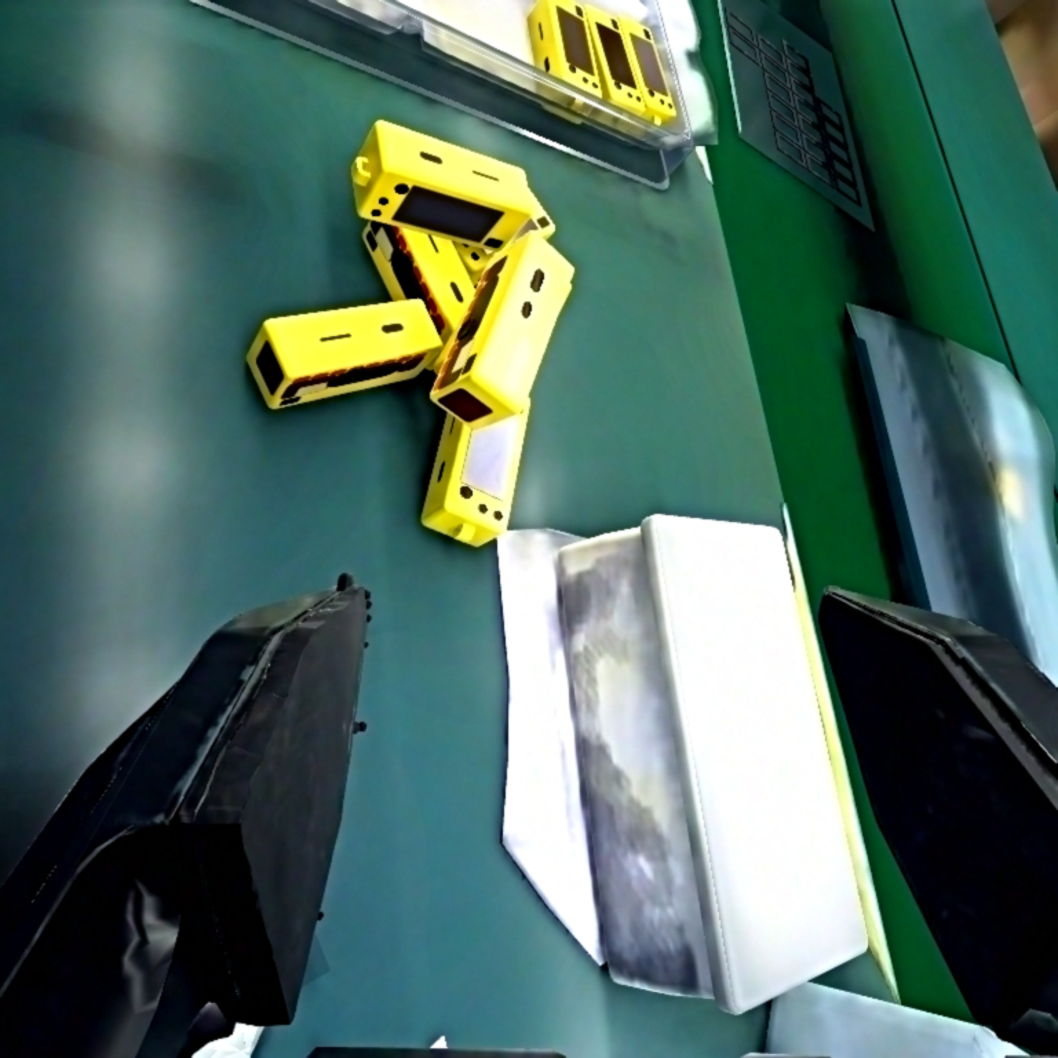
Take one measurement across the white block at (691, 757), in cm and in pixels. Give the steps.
True span ≈ 11.4 cm
Opposite edges: (502, 798), (822, 729)
Span in the image = √((822 - 502)² + (798 - 729)²) = 327 px
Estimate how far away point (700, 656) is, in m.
0.225
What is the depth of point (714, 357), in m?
0.390
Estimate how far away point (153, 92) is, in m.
0.244
